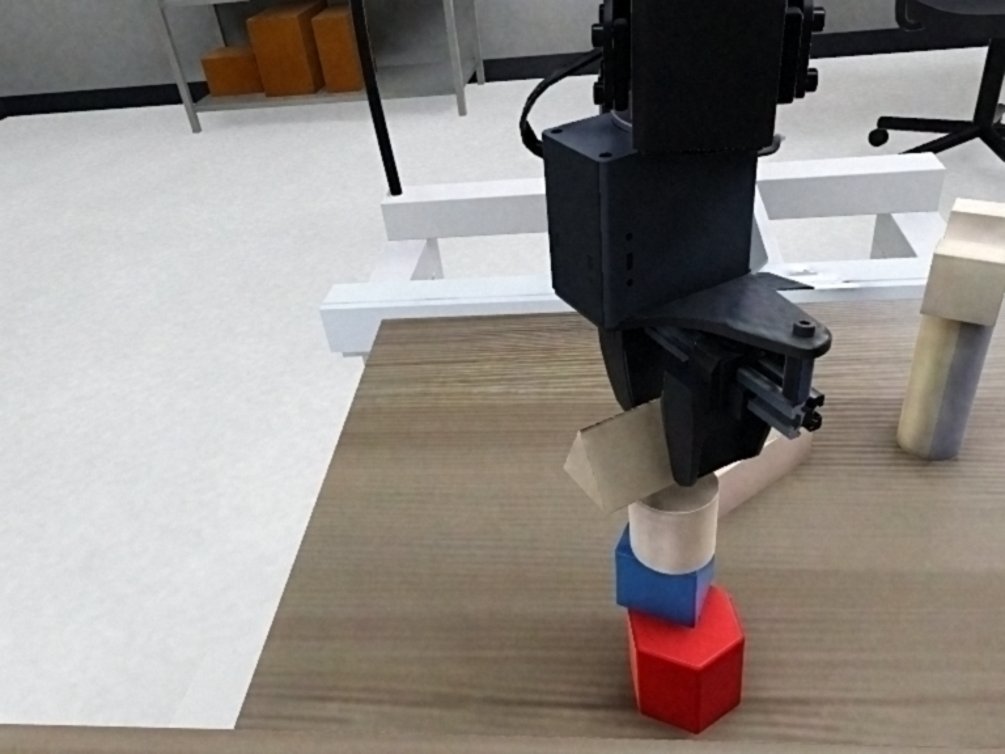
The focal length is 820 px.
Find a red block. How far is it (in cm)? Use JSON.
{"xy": [678, 659], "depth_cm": 28.7}
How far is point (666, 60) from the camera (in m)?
0.167
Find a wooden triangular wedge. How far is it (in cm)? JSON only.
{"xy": [635, 454], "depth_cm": 24.8}
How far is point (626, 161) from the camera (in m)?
0.185
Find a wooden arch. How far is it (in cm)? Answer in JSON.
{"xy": [974, 231], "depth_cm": 36.8}
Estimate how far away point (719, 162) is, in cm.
19.8
